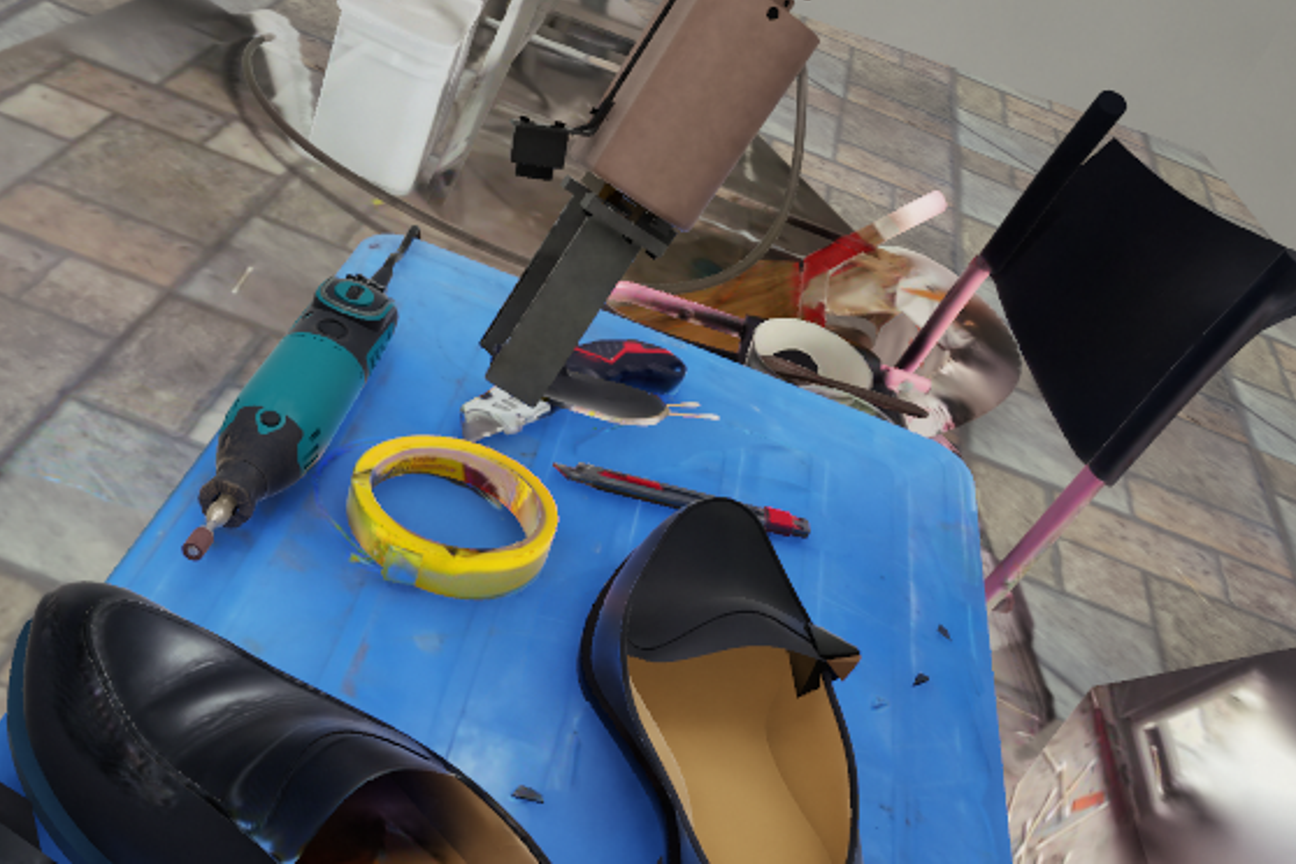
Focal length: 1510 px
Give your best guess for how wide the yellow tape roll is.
98 mm
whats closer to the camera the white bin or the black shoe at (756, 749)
the black shoe
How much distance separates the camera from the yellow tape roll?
698 mm
